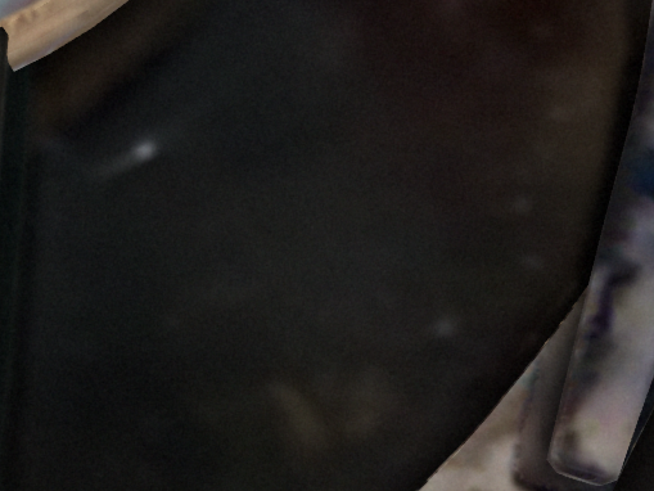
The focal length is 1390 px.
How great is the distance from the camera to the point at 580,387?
228 mm

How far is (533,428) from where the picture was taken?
0.769 feet

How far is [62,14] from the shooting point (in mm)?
254

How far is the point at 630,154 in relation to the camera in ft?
0.788

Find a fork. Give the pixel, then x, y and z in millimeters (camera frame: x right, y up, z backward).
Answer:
(623, 280), at (50, -6, -232)

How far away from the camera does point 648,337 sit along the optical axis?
23.0 centimetres
